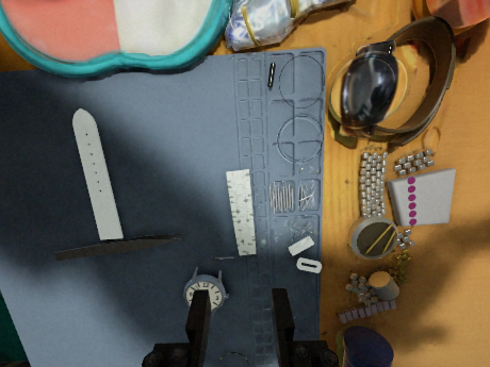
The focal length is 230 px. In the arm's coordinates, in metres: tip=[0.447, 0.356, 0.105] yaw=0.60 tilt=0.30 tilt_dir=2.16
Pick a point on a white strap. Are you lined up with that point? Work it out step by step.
White strap: at (102, 203)
Going straight down, the gripper lands at: (240, 241)
Offset right in the picture ≈ -0.106 m
Offset up in the picture ≈ 0.030 m
Picture right, in the arm's axes = (cos(yaw), sin(yaw)) = (cos(0.60), sin(0.60)) = (0.825, 0.565)
Picture up, in the arm's axes = (-sin(yaw), cos(yaw)) = (-0.565, 0.825)
Move = offset right × picture right + offset up × picture up = -0.106 × (0.825, 0.565) + 0.030 × (-0.565, 0.825) = (-0.104, -0.035) m
Target = tip + move = (0.447, 0.356) + (-0.104, -0.035) = (0.343, 0.321) m
Length of the move = √((-0.104)² + (-0.035)²) = 0.110 m
Lined up (within 0.02 m)? 0.110 ≥ 0.02, so no
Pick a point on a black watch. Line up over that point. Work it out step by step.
Black watch: at (378, 69)
Going straight down, the gripper lands at: (240, 241)
Offset right in the picture ≈ 0.081 m
Offset up in the picture ≈ 0.120 m
Picture right, in the arm's axes = (cos(yaw), sin(yaw)) = (cos(0.60), sin(0.60)) = (0.825, 0.565)
Picture up, in the arm's axes = (-sin(yaw), cos(yaw)) = (-0.565, 0.825)
Move = offset right × picture right + offset up × picture up = 0.081 × (0.825, 0.565) + 0.120 × (-0.565, 0.825) = (-0.001, 0.145) m
Target = tip + move = (0.447, 0.356) + (-0.001, 0.145) = (0.446, 0.501) m
Length of the move = √((-0.001)² + 0.145²) = 0.145 m
Already lined up (within 0.02 m)? 0.145 ≥ 0.02, so no
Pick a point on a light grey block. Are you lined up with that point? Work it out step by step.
Light grey block: at (413, 209)
Going straight down, the gripper lands at: (240, 241)
Offset right in the picture ≈ 0.132 m
Offset up in the picture ≈ 0.028 m
Picture right, in the arm's axes = (cos(yaw), sin(yaw)) = (cos(0.60), sin(0.60)) = (0.825, 0.565)
Picture up, in the arm's axes = (-sin(yaw), cos(yaw)) = (-0.565, 0.825)
Move = offset right × picture right + offset up × picture up = 0.132 × (0.825, 0.565) + 0.028 × (-0.565, 0.825) = (0.093, 0.098) m
Target = tip + move = (0.447, 0.356) + (0.093, 0.098) = (0.540, 0.454) m
Length of the move = √(0.093² + 0.098²) = 0.135 m
Lined up (within 0.02 m)? 0.135 ≥ 0.02, so no
